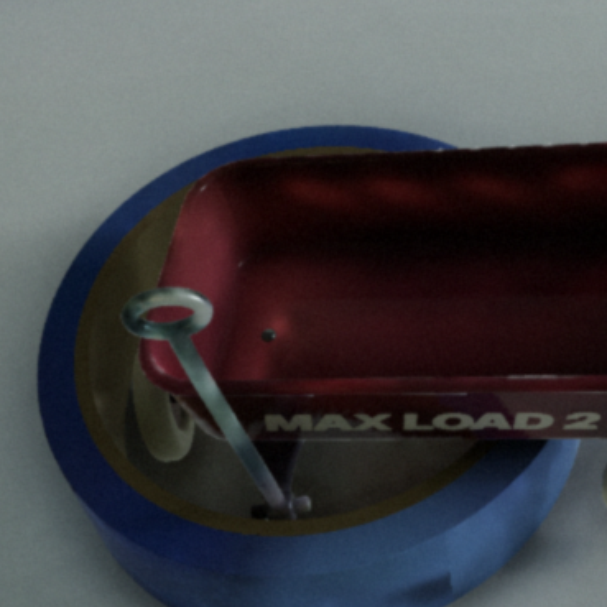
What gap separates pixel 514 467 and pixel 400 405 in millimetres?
22

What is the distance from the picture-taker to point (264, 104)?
27.5 centimetres

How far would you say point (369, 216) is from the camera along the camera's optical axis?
20.3cm

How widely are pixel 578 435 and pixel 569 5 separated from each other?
0.488ft

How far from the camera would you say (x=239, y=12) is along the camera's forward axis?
0.983ft

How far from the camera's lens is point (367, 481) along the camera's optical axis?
20.7 cm

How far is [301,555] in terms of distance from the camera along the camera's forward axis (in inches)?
6.82

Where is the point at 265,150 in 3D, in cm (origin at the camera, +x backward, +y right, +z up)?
(-22.9, -0.7, 3.0)

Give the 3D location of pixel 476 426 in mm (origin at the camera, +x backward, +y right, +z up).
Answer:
(-172, 26, -18)

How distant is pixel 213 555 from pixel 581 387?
60 millimetres

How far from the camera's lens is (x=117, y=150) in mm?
272

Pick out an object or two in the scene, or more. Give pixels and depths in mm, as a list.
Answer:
- red toy wagon [362, 333]: 195 mm

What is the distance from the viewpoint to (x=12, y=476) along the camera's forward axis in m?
0.220

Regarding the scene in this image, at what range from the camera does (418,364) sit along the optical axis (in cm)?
18.8
